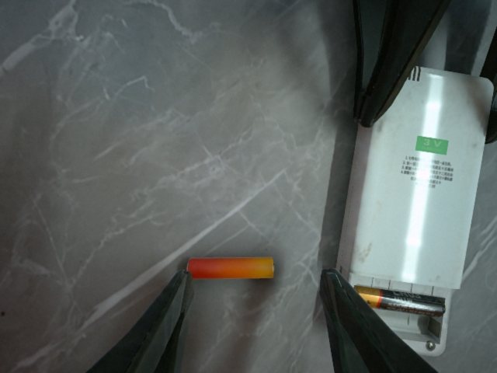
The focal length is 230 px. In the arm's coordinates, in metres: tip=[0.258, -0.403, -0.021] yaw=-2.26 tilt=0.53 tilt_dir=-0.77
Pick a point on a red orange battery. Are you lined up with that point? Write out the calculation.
Red orange battery: pixel (255, 266)
Spot straight below the gripper: (254, 270)
Error right in the image: about 0.001 m
Error up in the image: about 0.002 m
Image right, in the arm's axes = (cos(yaw), sin(yaw)) = (cos(-2.26), sin(-2.26)) = (-0.636, -0.772)
Image up, in the arm's axes = (-sin(yaw), cos(yaw)) = (0.772, -0.636)
Move = error right * image right + error up * image up = 0.001 * (-0.636, -0.772) + 0.002 * (0.772, -0.636) = (0.001, -0.002) m
Goal = tip + move = (0.258, -0.403) + (0.001, -0.002) = (0.259, -0.405) m
Distance to move = sqrt(0.001^2 + (-0.002)^2) = 0.002 m
Lined up (within 0.02 m)? 0.002 < 0.02, so yes
